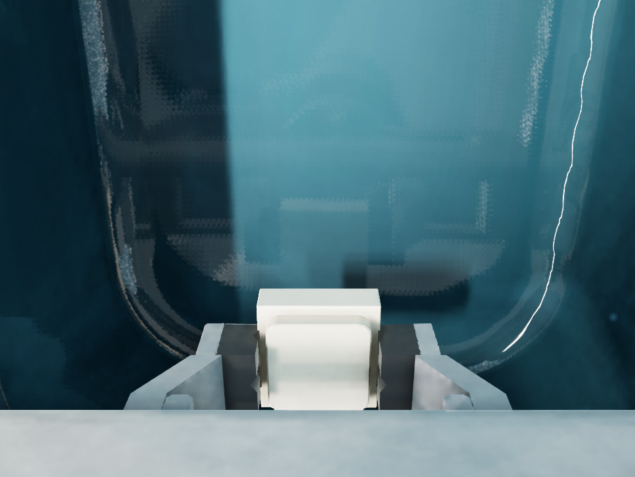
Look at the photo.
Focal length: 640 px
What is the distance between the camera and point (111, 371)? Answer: Looking through the camera, point (111, 371) is about 18.9 cm away.
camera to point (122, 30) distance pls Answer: Relative to the camera, point (122, 30) sits at a depth of 17.6 cm.
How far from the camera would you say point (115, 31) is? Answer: Point (115, 31) appears at a camera distance of 17.6 cm.
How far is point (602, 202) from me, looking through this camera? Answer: The camera is separated from point (602, 202) by 17.8 cm.
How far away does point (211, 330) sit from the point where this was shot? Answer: From the lens, point (211, 330) is about 16.5 cm away.
